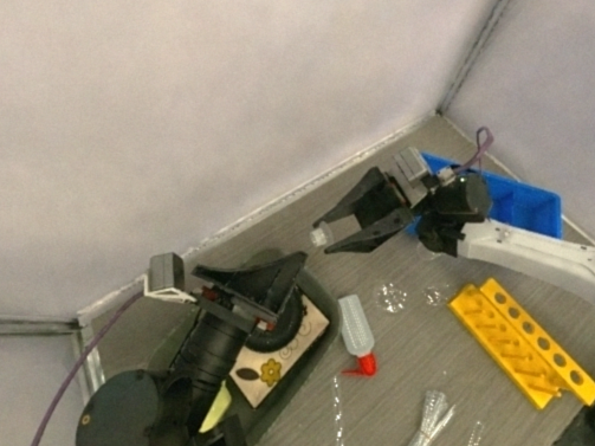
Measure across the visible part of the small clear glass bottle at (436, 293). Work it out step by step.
Real size ≈ 7.1 cm
Edge pixels: (422, 293), (453, 293)
Size in the image = 453 - 422 = 31 px
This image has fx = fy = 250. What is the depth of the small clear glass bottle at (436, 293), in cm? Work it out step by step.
Depth = focal length * real size / size in the image = 250 * 7.1 / 31 = 57.3 cm
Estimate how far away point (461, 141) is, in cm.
80.0
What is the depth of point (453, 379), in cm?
52.0
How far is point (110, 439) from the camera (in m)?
0.175
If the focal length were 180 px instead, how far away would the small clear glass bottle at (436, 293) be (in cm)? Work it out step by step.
Depth = focal length * real size / size in the image = 180 * 7.1 / 31 = 41.2 cm
